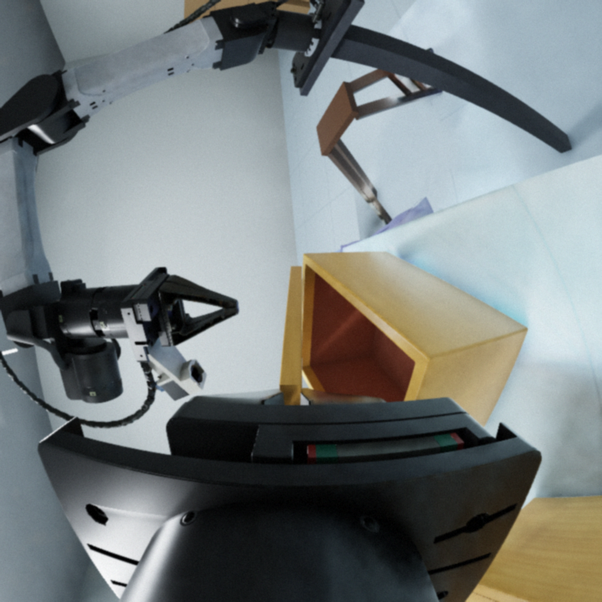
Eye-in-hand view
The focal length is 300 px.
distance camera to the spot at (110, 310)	10.1 in
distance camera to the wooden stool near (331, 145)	41.0 in
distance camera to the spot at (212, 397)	2.8 in
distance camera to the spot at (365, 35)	12.3 in
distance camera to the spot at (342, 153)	49.2 in
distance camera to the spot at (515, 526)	4.0 in
